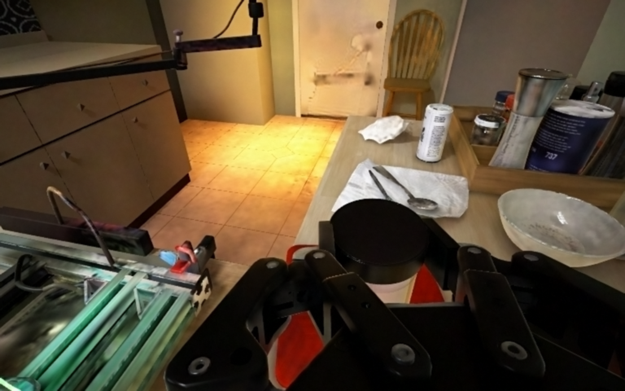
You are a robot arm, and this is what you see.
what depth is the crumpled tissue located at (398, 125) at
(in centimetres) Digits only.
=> 70.0
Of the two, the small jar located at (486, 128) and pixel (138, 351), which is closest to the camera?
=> pixel (138, 351)
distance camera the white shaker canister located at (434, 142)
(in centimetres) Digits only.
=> 61.5
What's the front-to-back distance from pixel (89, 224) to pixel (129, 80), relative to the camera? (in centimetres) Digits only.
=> 120.3
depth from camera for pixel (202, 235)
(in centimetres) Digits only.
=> 181.8
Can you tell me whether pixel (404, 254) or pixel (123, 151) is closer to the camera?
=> pixel (404, 254)
